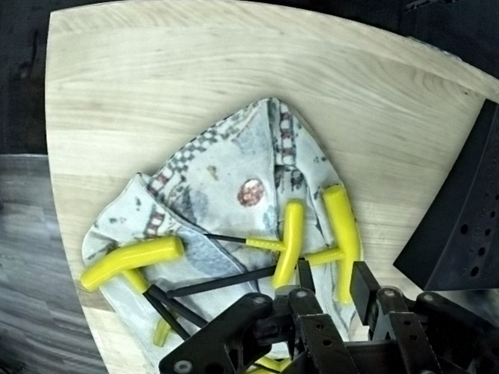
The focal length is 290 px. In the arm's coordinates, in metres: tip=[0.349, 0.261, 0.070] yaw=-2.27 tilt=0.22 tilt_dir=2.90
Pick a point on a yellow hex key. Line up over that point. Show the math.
Yellow hex key: pixel (152, 290)
Where the gripper would land: (307, 217)
Gap right in the image ~ -0.142 m
Gap up in the image ~ -0.072 m
Image right, in the arm's axes = (cos(yaw), sin(yaw)) = (cos(-2.27), sin(-2.27)) = (-0.644, -0.765)
Image up, in the arm's axes = (-sin(yaw), cos(yaw)) = (0.765, -0.644)
Move = gap right * image right + gap up * image up = -0.142 * (-0.644, -0.765) + (-0.072) * (0.765, -0.644) = (0.036, 0.155) m
Target = tip + move = (0.349, 0.261) + (0.036, 0.155) = (0.385, 0.416) m
Distance to move = sqrt(0.036**2 + 0.155**2) = 0.159 m
Lined up before the move (within 0.02 m)? 0.159 >= 0.02, so no
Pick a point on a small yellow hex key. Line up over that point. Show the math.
Small yellow hex key: pixel (294, 211)
Where the gripper would land: (307, 217)
Gap right in the image ~ -0.012 m
Gap up in the image ~ 0.010 m
Image right, in the arm's axes = (cos(yaw), sin(yaw)) = (cos(-2.27), sin(-2.27)) = (-0.644, -0.765)
Image up, in the arm's axes = (-sin(yaw), cos(yaw)) = (0.765, -0.644)
Move = gap right * image right + gap up * image up = -0.012 * (-0.644, -0.765) + 0.010 * (0.765, -0.644) = (0.015, 0.003) m
Target = tip + move = (0.349, 0.261) + (0.015, 0.003) = (0.364, 0.264) m
Distance to move = sqrt(0.015**2 + 0.003**2) = 0.015 m
Lined up before the move (within 0.02 m)? 0.015 < 0.02, so yes
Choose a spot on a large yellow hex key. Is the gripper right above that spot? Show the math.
Large yellow hex key: pixel (129, 254)
Where the gripper would land: (307, 217)
Gap right in the image ~ -0.154 m
Gap up in the image ~ -0.029 m
Image right, in the arm's axes = (cos(yaw), sin(yaw)) = (cos(-2.27), sin(-2.27)) = (-0.644, -0.765)
Image up, in the arm's axes = (-sin(yaw), cos(yaw)) = (0.765, -0.644)
Move = gap right * image right + gap up * image up = -0.154 * (-0.644, -0.765) + (-0.029) * (0.765, -0.644) = (0.077, 0.136) m
Target = tip + move = (0.349, 0.261) + (0.077, 0.136) = (0.426, 0.397) m
Distance to move = sqrt(0.077**2 + 0.136**2) = 0.156 m
Lined up (within 0.02 m)? 0.156 >= 0.02, so no
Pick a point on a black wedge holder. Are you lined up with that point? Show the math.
Black wedge holder: pixel (450, 254)
Where the gripper would land: (307, 217)
Gap right in the image ~ 0.139 m
Gap up in the image ~ -0.027 m
Image right, in the arm's axes = (cos(yaw), sin(yaw)) = (cos(-2.27), sin(-2.27)) = (-0.644, -0.765)
Image up, in the arm's axes = (-sin(yaw), cos(yaw)) = (0.765, -0.644)
Move = gap right * image right + gap up * image up = 0.139 * (-0.644, -0.765) + (-0.027) * (0.765, -0.644) = (-0.110, -0.089) m
Target = tip + move = (0.349, 0.261) + (-0.110, -0.089) = (0.239, 0.172) m
Distance to move = sqrt((-0.110)**2 + (-0.089)**2) = 0.141 m
Lined up (within 0.02 m)? 0.141 >= 0.02, so no
